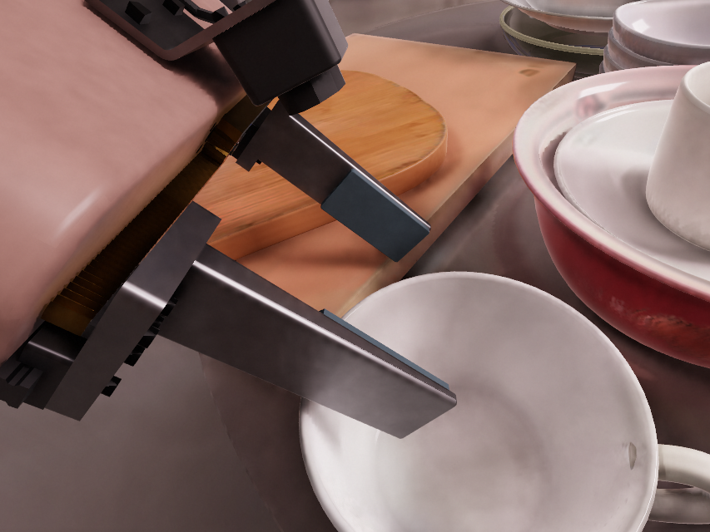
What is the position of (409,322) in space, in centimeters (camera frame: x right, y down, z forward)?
(2.1, 2.1, 15.1)

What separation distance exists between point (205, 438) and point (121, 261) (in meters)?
0.642

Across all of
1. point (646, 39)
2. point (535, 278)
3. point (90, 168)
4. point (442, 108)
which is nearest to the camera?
point (90, 168)

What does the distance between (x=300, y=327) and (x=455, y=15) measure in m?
0.603

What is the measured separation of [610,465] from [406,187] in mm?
159

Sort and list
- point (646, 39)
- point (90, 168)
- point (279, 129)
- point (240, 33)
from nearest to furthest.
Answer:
point (90, 168), point (240, 33), point (279, 129), point (646, 39)

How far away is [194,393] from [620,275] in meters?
0.695

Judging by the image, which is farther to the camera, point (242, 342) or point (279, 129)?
point (279, 129)

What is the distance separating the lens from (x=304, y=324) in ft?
0.291

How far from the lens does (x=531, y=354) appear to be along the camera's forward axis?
0.470ft

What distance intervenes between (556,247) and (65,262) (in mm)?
158

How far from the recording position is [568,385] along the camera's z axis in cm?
13.2

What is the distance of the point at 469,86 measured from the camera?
323mm

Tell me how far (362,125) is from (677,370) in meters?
0.207

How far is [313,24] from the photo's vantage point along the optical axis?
0.288 feet

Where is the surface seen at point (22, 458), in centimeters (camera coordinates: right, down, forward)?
(-49.5, 28.9, 65.6)

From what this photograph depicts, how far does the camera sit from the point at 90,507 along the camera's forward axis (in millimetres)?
590

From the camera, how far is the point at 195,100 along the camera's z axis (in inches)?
3.71

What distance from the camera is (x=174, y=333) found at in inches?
3.56

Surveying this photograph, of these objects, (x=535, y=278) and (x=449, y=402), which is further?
(x=535, y=278)

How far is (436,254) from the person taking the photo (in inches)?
8.92

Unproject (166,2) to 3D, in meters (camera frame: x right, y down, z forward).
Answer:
(-0.046, -0.065, 0.105)

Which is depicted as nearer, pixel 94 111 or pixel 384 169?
pixel 94 111
